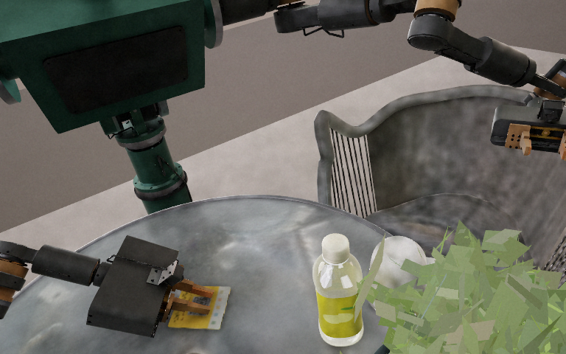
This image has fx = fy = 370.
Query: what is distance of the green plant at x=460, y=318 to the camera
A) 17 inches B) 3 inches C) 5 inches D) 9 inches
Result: D)
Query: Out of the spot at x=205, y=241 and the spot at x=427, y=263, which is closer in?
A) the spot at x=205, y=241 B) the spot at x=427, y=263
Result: B)
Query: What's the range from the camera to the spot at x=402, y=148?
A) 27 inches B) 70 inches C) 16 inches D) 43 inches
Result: D)
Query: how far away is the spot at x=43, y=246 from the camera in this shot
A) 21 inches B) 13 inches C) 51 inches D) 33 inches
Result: A)
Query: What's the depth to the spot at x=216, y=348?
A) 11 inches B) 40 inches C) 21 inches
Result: C)
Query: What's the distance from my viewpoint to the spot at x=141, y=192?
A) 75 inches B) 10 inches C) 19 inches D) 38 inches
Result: D)
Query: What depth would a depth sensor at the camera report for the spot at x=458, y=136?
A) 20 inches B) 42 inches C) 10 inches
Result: B)
